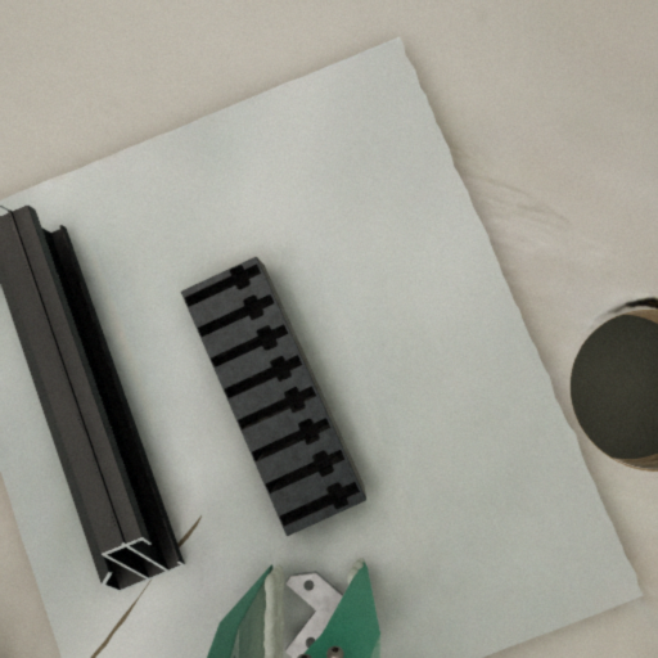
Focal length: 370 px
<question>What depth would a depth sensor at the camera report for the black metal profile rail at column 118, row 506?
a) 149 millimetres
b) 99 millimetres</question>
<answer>a) 149 millimetres</answer>
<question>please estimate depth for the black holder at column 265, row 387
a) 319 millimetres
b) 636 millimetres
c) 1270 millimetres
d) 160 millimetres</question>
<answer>d) 160 millimetres</answer>
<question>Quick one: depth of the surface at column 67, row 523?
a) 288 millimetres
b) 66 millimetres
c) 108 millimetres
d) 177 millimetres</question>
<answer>d) 177 millimetres</answer>
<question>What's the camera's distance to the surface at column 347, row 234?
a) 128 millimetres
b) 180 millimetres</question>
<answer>b) 180 millimetres</answer>
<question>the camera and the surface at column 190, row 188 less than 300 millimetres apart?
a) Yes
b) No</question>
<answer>a) Yes</answer>
